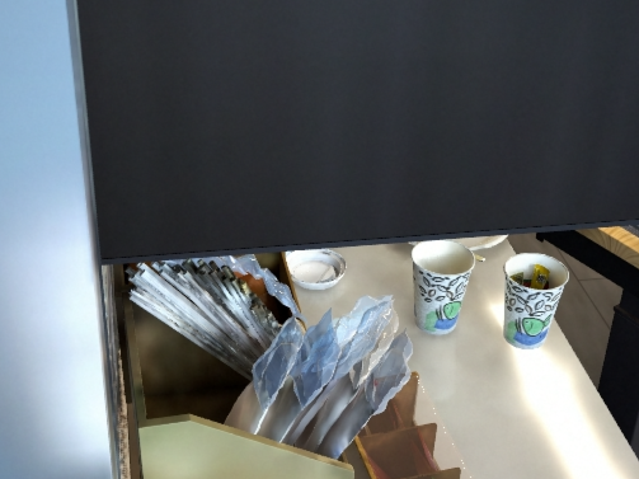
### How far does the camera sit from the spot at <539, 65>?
about 53.9 cm

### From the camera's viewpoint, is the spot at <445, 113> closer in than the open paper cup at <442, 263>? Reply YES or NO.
YES

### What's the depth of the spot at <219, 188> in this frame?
about 54.5 cm

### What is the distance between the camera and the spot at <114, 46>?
about 49.1 cm

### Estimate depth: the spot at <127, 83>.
about 50.3 cm

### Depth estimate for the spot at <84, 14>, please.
about 48.0 cm

